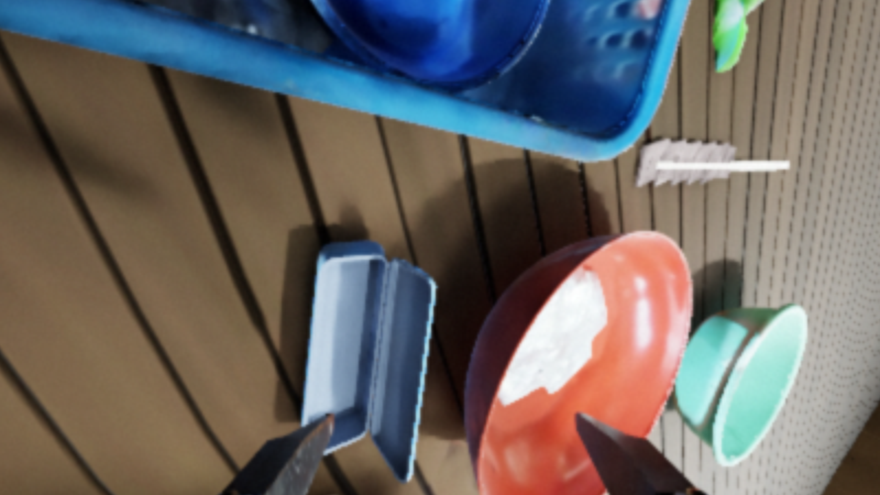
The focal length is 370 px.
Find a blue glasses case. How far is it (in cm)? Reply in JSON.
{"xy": [337, 287], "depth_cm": 27.2}
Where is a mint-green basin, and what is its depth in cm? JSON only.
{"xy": [724, 390], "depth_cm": 49.6}
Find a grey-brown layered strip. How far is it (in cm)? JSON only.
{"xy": [687, 168], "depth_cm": 46.5}
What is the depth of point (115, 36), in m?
0.098
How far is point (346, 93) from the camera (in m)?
0.130
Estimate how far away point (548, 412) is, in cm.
42.4
